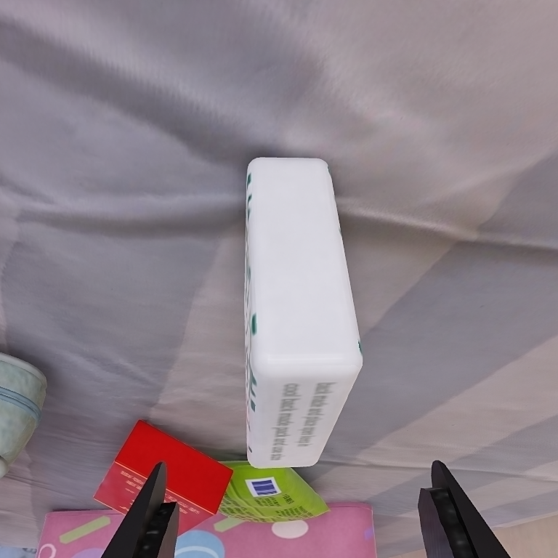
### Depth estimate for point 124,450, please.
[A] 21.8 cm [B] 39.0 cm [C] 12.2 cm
A

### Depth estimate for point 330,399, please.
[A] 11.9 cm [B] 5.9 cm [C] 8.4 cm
C

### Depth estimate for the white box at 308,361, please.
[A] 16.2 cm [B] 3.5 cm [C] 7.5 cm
C

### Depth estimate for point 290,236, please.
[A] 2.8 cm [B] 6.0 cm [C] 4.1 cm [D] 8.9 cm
D

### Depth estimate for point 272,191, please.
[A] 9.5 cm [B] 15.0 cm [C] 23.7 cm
A

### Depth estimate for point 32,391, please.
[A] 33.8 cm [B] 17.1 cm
B

